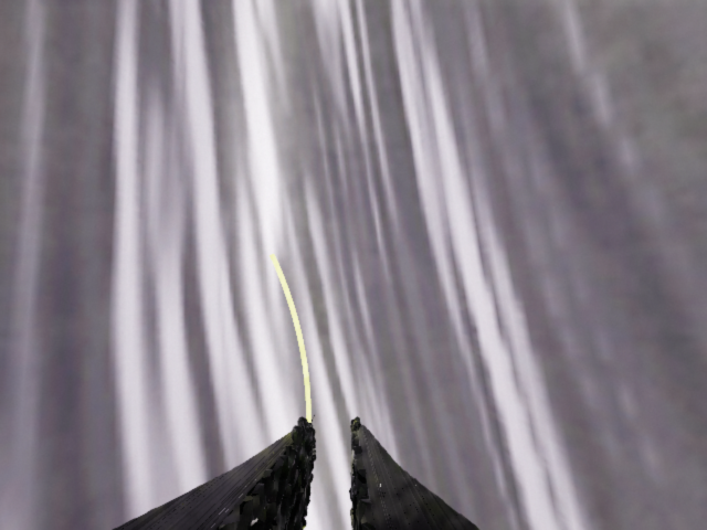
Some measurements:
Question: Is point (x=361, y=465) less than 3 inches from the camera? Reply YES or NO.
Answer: YES

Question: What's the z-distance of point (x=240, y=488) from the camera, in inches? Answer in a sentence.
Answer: The distance between the lens and point (x=240, y=488) is 1.3 inches.

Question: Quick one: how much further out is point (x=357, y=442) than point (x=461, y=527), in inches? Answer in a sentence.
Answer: Point (x=357, y=442) sits deeper in the scene than point (x=461, y=527), by 1.2 inches.

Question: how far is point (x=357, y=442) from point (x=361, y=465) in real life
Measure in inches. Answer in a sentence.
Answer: Taking depth into account, point (x=361, y=465) and point (x=357, y=442) are 0.5 inches apart.

